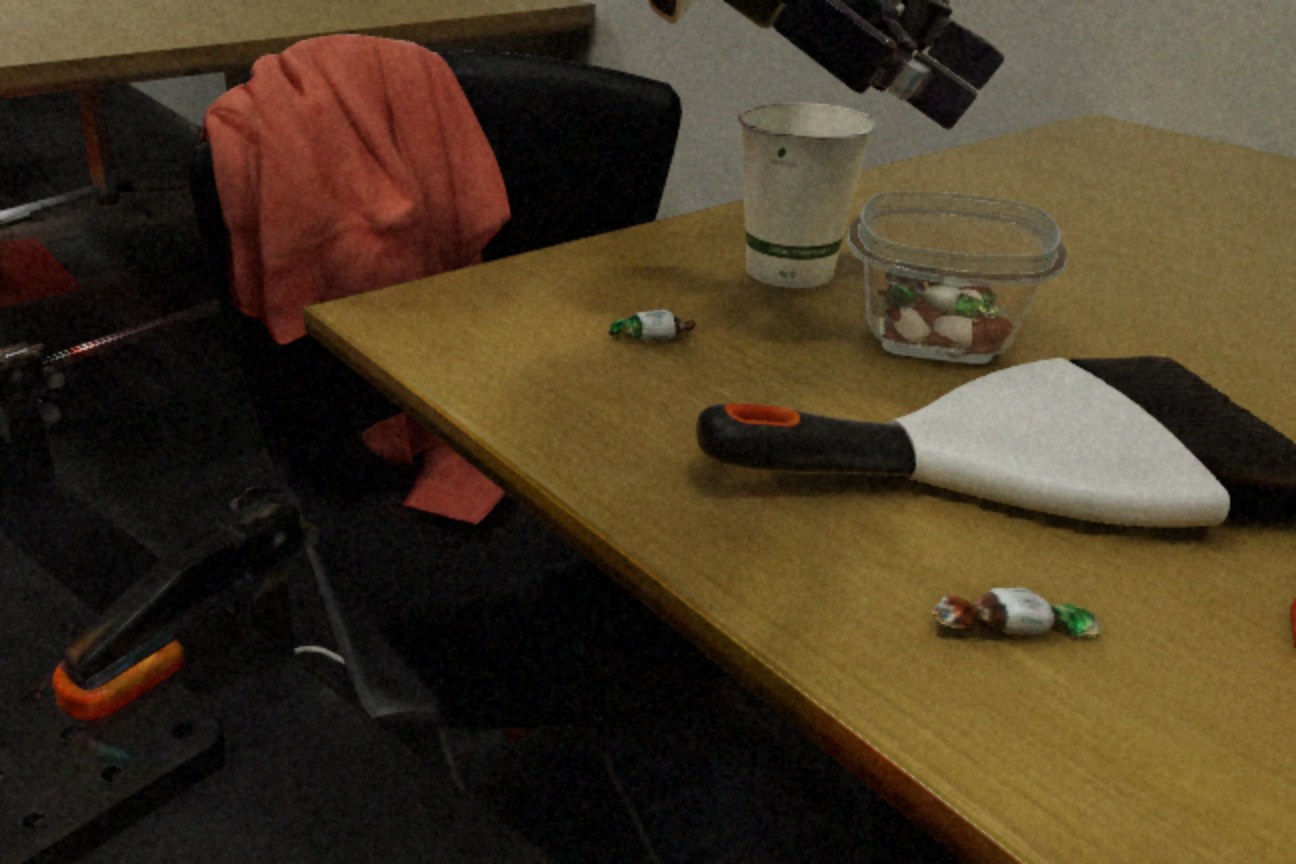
<question>Edge to edge, how wide is the white paper cup at (817, 191)?
a: 7.2 cm b: 11.9 cm</question>
<answer>a</answer>
<question>how long the white paper cup at (817, 191) in real life
a: 20.0 cm b: 13.0 cm</question>
<answer>b</answer>
<question>Give an estimate of the distance between the coral red garment at (319, 205) and the white paper cup at (817, 191).
a: 41.7 cm b: 200.0 cm c: 437.6 cm d: 91.4 cm</question>
<answer>a</answer>
<question>Which lies at the greater depth: the wrapped candy at (995, 613) or the plastic container at (985, 257)?
a: the plastic container b: the wrapped candy</question>
<answer>a</answer>
